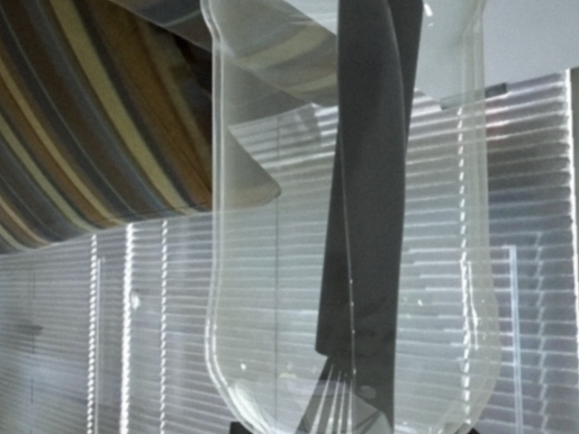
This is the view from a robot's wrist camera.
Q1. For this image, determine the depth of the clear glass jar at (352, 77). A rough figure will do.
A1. 12 centimeters

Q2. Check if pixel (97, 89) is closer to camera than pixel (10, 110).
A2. yes

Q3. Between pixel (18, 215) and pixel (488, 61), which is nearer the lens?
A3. pixel (488, 61)

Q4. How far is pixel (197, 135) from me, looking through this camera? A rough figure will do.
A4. 45 centimeters

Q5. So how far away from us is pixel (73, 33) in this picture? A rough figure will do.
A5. 43 centimeters

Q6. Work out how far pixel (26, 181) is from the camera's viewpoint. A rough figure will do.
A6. 62 centimeters

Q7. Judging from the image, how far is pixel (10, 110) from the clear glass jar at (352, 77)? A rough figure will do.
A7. 54 centimeters

